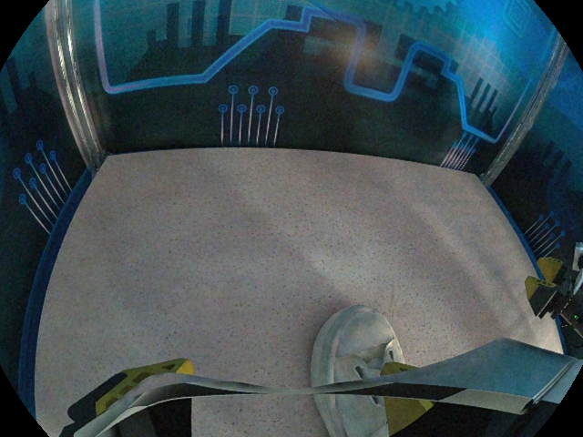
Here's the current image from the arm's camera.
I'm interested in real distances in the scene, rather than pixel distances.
Measured point to point, the point at x=519, y=152 and the point at x=363, y=13 are seventy centimetres apart.
Relative to the point at x=383, y=257, the point at x=535, y=190 is further back by nine centimetres.
The camera sees the point at x=127, y=297 at a depth of twenty-two centimetres.
Of the point at x=340, y=416 and the point at x=519, y=152, the one nearer the lens is the point at x=340, y=416.
Between the point at x=443, y=64 and the point at x=363, y=13, the one that lies farther from the camera is the point at x=443, y=64.
